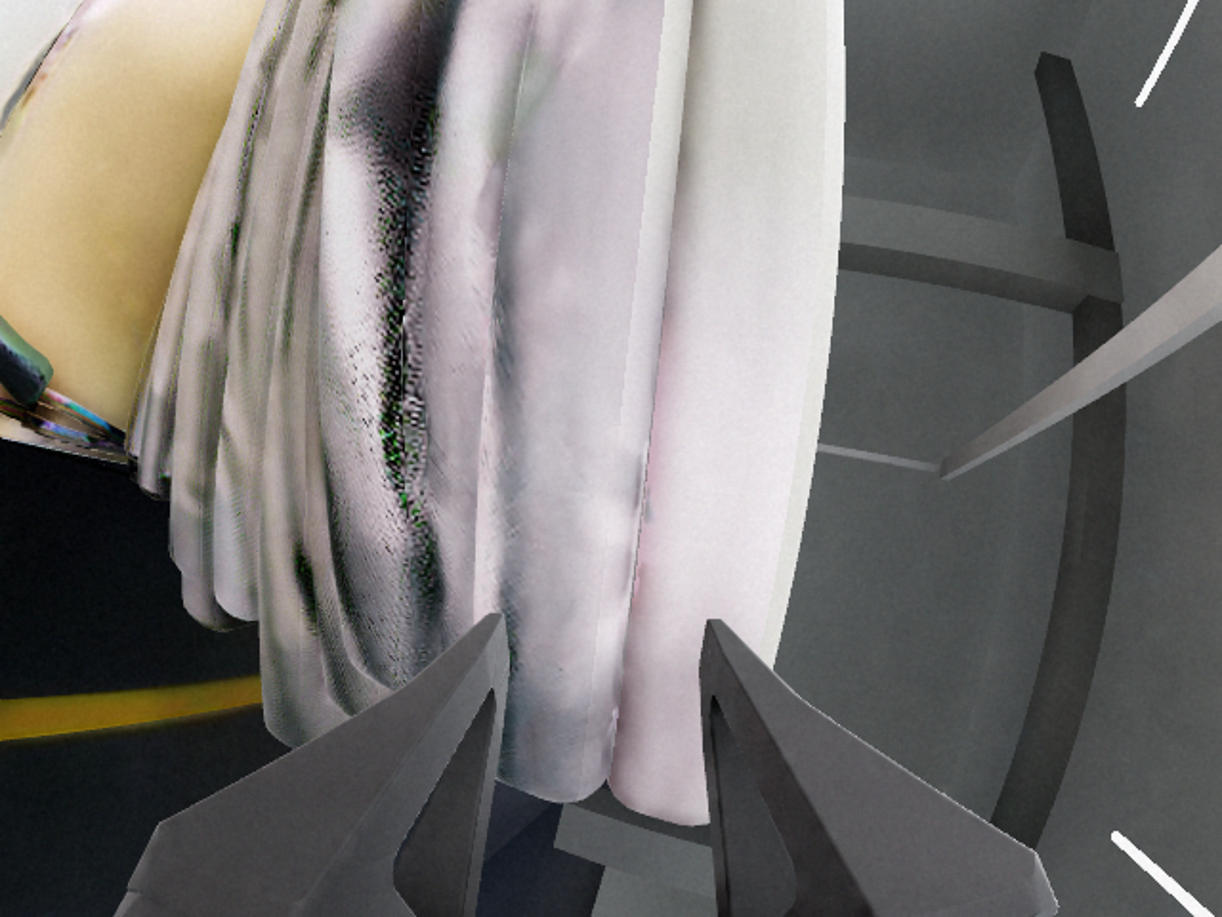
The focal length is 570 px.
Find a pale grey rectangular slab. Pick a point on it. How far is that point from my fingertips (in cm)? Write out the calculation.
Where the fingertips would meet: pixel (604, 641), depth ~ 10.8 cm
Pale grey rectangular slab: pixel (749, 365), depth ~ 11.2 cm
Ahead = object depth - fingertip depth = 11.2 - 10.8 = 0.4 cm
Right of the fingertips ~ 2.9 cm
Down from the fingertips ~ -5.4 cm
Straight-line distance = sqrt(ahead**2 + right**2 + down**2) = sqrt(0.4**2 + 2.9**2 + (-5.4)**2) = 6.1 cm
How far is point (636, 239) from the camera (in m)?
0.111
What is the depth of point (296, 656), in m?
0.184
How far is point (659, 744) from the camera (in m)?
0.132
